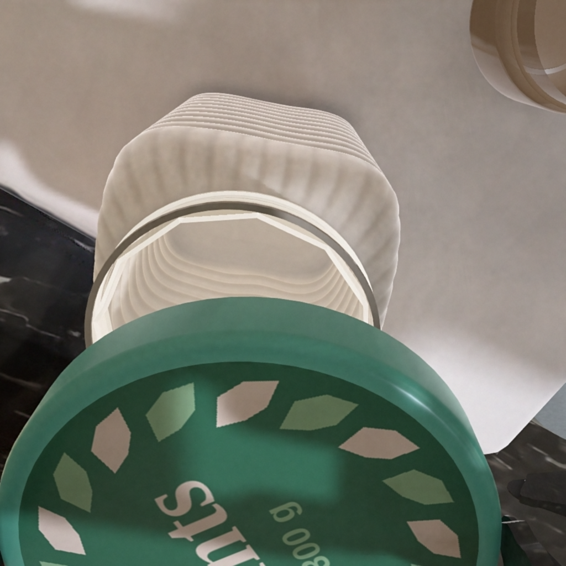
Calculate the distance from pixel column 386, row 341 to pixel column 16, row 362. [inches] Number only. 37.9
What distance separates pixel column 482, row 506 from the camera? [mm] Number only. 90
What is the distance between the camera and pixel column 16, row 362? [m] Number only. 0.925
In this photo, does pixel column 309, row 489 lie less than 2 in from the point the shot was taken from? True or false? false
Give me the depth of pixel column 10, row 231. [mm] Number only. 837
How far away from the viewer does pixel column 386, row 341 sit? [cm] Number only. 9.0
